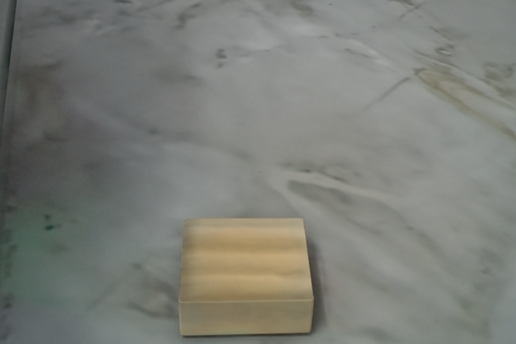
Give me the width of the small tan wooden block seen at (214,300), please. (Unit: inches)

1.2

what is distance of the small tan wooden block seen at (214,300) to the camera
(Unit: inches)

7.3

